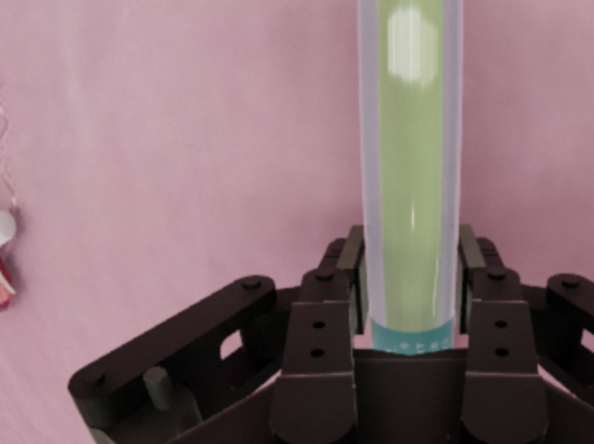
<question>From this vantage point, how far off is pixel x=4, y=238? Roughly is fine.</question>
<answer>The depth is 21 centimeters.</answer>
<question>What's the camera's distance to pixel x=493, y=378? Roughly is fine.</question>
<answer>Depth: 6 centimeters.</answer>
<question>i need the depth for pixel x=245, y=425
Roughly is fine.</question>
<answer>It's 7 centimeters away.</answer>
<question>distance pixel x=4, y=238 and pixel x=388, y=367
Roughly is fine.</question>
<answer>It comes to 23 centimeters.</answer>
<question>Camera-to-pixel x=237, y=354 range? Roughly is fine.</question>
<answer>I'd say 12 centimeters.</answer>
<question>Pixel x=388, y=367 — depth? Roughly is fine.</question>
<answer>Estimated at 8 centimeters.</answer>
<question>Is pixel x=498, y=402 less than 2 centimeters away from where the picture was taken? Yes or no?</question>
<answer>no</answer>
